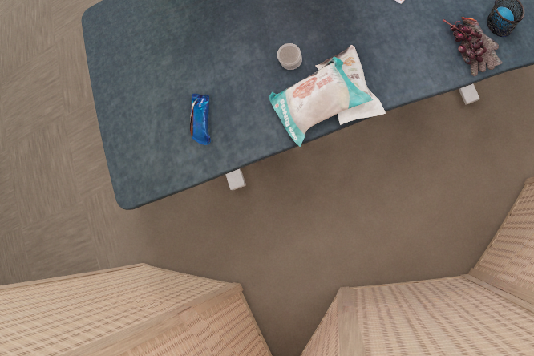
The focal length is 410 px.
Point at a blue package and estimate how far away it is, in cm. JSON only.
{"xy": [202, 126], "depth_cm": 108.6}
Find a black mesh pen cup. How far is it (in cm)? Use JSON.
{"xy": [489, 21], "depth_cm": 99.3}
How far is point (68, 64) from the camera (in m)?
2.093
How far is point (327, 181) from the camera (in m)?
1.774
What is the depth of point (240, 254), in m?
1.808
